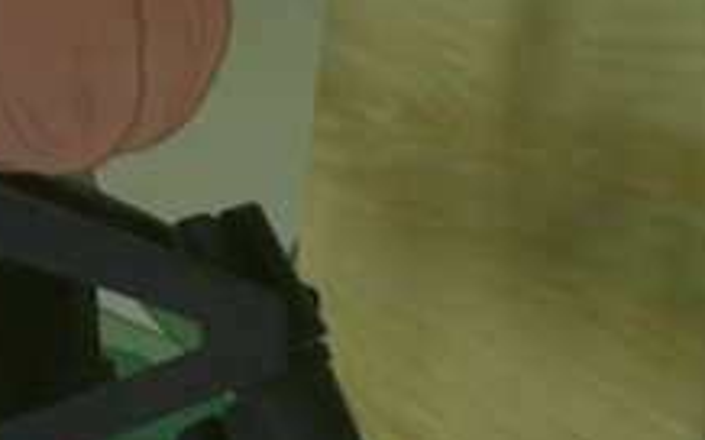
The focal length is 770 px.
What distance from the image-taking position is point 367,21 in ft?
1.615

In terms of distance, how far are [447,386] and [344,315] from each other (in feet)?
0.422

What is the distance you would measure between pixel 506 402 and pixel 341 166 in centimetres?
22.1

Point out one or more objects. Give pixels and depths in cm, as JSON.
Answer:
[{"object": "black tabletop tripod", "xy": [299, 428], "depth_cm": 15.0}]

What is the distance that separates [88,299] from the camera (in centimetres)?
19.3

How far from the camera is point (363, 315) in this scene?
0.484 metres

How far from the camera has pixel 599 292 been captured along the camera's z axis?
0.986 feet

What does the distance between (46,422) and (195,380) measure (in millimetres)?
28

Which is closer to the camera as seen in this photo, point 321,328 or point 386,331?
point 321,328

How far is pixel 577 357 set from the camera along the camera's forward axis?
310mm

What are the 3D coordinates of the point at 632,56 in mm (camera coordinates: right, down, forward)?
(106, -60, 294)

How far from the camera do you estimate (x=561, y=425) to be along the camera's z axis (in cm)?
31.6

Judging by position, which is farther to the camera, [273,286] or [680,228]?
[680,228]

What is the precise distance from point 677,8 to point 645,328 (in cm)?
11.4

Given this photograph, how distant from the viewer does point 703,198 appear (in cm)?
26.0

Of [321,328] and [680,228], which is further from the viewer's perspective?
[680,228]

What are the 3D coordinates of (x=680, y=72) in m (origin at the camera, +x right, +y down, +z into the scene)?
(0.116, -0.051, 0.273)

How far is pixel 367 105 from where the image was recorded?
0.489 m
